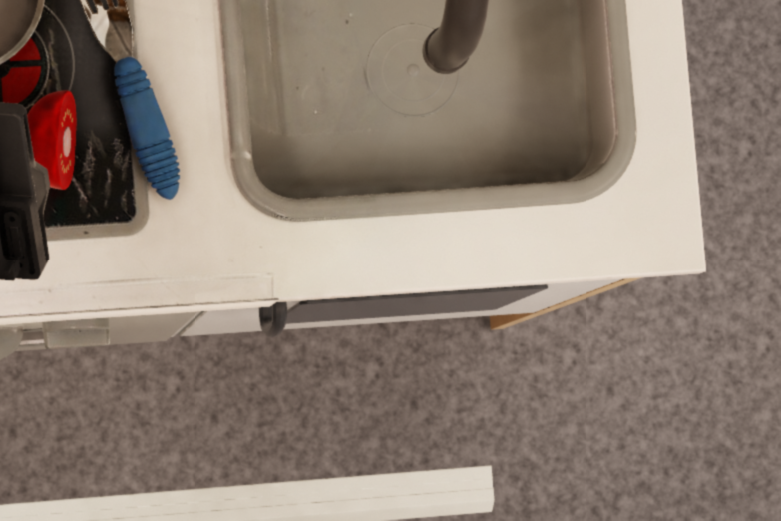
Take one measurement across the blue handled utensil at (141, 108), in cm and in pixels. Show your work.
Real span ≈ 11.8 cm
Edges: (106, 10), (173, 196)
Span in the image = √((173 − 106)² + (196 − 10)²) = 198 px
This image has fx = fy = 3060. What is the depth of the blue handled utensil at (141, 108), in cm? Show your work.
Distance from the camera = focal length × real span ÷ span in the image = 3060 × 11.8 ÷ 198 = 182.4 cm
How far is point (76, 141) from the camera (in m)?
1.794
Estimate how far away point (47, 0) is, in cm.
180.3
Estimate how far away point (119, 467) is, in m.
2.413
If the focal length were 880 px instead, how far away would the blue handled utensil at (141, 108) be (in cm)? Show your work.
Distance from the camera = focal length × real span ÷ span in the image = 880 × 11.8 ÷ 198 = 52.4 cm
